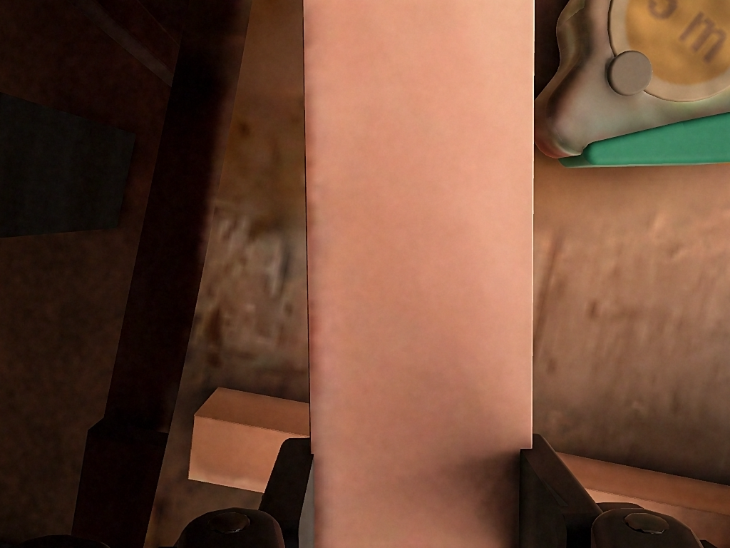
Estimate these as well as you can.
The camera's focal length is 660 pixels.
1. Find the distance between the surface at 651,287 and the camera. Measure in inches. Leave out the unit.
8.5
2. Find the distance between the surface at 438,46 and the camera. Measure in inches. Leave out the unit.
4.4
3. Find the distance between the surface at 246,307 and the camera. Measure in inches. Leave out the unit.
8.6
4. Find the distance between the surface at 662,18 and the camera. Measure in inches. Leave out the unit.
6.9
